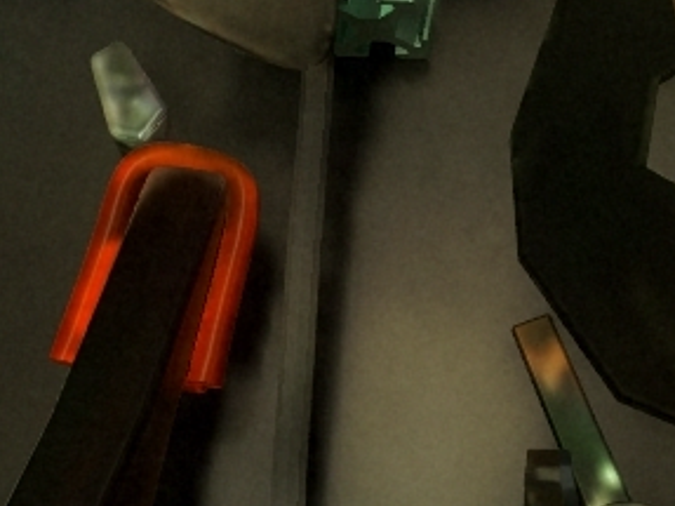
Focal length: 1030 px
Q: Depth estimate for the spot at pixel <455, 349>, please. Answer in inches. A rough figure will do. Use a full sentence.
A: In camera coordinates, the spot at pixel <455, 349> has a depth of 8 inches.
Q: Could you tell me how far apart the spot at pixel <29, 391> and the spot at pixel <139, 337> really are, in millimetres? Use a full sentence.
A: Between the spot at pixel <29, 391> and the spot at pixel <139, 337>, the distance is 44 millimetres.
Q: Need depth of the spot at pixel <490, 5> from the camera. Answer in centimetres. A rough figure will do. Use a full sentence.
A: The spot at pixel <490, 5> is at a depth of 22 centimetres.
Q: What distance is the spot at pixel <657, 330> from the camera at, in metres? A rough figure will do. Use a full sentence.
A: Relative to the camera, the spot at pixel <657, 330> sits at a depth of 0.18 metres.
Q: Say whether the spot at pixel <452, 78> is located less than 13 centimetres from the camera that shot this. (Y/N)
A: N
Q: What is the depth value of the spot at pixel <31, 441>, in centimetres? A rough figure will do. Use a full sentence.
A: Seen from the camera, the spot at pixel <31, 441> lies at a depth of 19 centimetres.
